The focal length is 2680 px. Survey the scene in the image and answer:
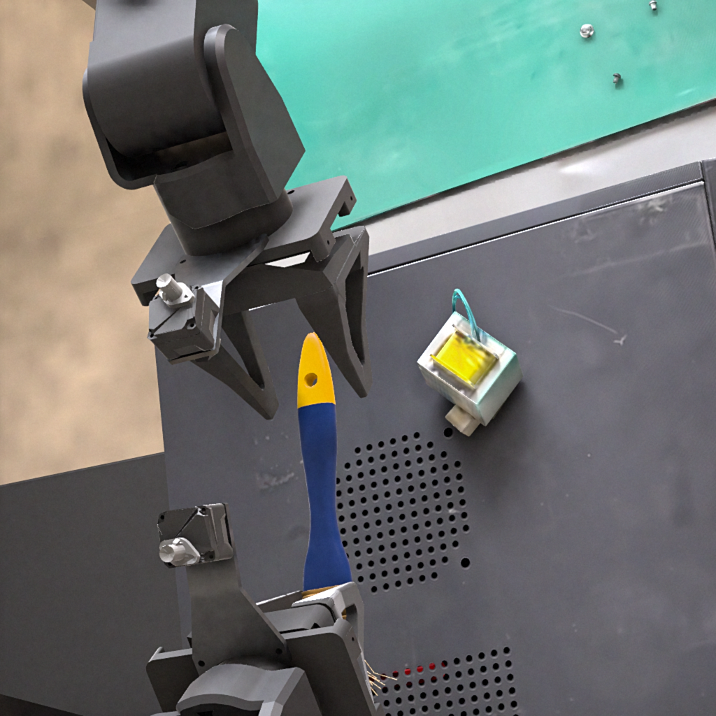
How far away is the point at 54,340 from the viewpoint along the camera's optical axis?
2638 mm

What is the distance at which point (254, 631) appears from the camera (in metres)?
1.211

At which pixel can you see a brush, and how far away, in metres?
(313, 440), 1.335 metres

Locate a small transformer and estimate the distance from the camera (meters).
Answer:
(448, 363), 1.389 meters

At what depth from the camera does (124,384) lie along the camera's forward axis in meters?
2.589

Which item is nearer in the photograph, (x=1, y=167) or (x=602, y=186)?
(x=602, y=186)

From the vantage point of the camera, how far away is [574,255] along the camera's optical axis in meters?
1.416

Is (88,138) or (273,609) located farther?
(88,138)

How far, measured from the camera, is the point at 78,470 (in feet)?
7.515

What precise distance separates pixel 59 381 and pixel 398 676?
127.1 cm

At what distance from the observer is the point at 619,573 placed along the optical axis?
1360mm

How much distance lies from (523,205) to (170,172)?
42.5 centimetres

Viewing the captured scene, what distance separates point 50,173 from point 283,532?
1.300 metres

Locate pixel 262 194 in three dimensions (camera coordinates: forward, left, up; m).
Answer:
(1.249, 0.044, 0.076)

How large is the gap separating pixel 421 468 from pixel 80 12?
4.599ft

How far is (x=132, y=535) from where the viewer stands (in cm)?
225.0

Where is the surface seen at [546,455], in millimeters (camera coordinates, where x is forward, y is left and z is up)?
(1394, -98, -51)

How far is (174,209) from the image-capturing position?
4.129 ft

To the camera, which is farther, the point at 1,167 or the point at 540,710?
the point at 1,167
